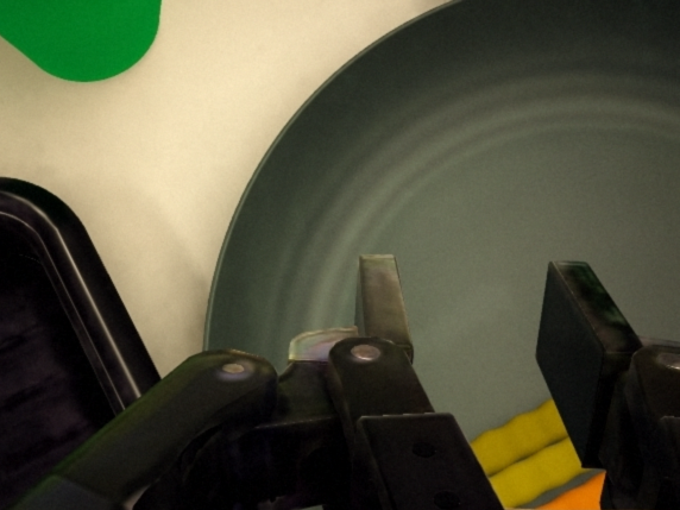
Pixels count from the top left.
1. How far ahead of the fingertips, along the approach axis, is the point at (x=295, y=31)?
0.178 m from the fingertips.
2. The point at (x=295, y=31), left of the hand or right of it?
Left, that's it.
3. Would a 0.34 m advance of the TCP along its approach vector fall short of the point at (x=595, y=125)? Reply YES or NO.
NO.
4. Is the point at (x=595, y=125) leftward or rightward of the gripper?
Going by the photo, right.
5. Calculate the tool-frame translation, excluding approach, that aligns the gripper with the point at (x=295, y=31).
Shift 0.037 m to the left and 0.023 m up.
